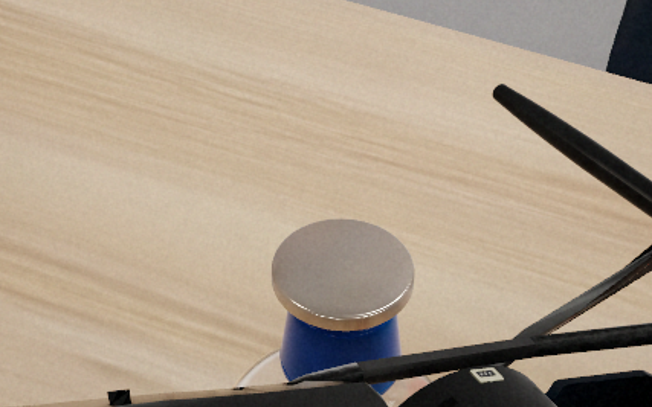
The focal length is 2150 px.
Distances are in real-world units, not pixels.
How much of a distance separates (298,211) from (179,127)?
76mm

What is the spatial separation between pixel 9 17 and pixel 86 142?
96mm

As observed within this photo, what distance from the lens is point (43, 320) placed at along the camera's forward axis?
896 mm

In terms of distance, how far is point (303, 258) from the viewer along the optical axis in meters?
0.709

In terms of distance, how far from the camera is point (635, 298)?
915mm

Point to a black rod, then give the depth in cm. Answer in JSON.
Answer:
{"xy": [590, 157], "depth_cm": 81.1}

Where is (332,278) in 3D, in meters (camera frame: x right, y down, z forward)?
(0.002, 0.024, 0.703)

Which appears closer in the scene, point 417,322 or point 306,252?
point 306,252

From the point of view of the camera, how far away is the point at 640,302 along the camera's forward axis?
35.97 inches

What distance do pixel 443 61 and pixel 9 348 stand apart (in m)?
0.262

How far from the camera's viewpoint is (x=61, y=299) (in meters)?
0.905

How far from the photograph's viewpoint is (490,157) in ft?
3.194

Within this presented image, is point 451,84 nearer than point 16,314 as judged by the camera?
No

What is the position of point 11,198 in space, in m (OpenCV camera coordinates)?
(-0.138, -0.002, 0.946)

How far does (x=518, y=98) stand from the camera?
834 mm

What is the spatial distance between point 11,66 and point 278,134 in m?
0.133

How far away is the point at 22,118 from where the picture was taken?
983 millimetres

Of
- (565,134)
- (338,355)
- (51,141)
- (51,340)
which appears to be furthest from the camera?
(51,141)
